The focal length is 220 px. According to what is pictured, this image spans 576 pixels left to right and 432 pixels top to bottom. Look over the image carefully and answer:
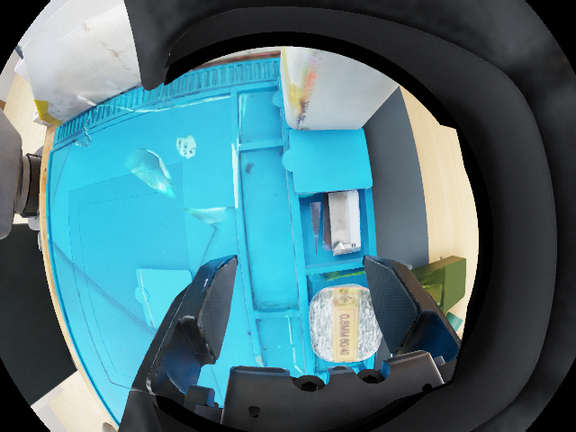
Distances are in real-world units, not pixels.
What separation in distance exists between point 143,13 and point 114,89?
7.78 inches

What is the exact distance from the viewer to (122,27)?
0.07 m

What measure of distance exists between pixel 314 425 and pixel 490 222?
0.099ft

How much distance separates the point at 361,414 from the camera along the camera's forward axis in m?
0.02

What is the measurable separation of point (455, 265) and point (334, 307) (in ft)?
0.32

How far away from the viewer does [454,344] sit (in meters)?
0.04

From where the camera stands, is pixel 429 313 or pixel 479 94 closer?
pixel 479 94

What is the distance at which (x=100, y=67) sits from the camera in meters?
0.09

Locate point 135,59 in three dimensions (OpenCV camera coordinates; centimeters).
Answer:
(-10.7, -10.9, 10.1)

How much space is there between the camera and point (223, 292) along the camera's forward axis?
82 millimetres

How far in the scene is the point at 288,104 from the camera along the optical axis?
0.334 ft

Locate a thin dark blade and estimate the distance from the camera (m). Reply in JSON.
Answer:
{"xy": [317, 208], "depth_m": 0.133}

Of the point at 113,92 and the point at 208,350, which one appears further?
the point at 113,92

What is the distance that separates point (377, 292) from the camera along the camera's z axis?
90mm

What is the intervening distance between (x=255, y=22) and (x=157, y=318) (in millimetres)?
179

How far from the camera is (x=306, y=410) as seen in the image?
2.2 cm

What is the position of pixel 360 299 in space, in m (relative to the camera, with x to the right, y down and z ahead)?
(0.041, 0.047, 0.114)
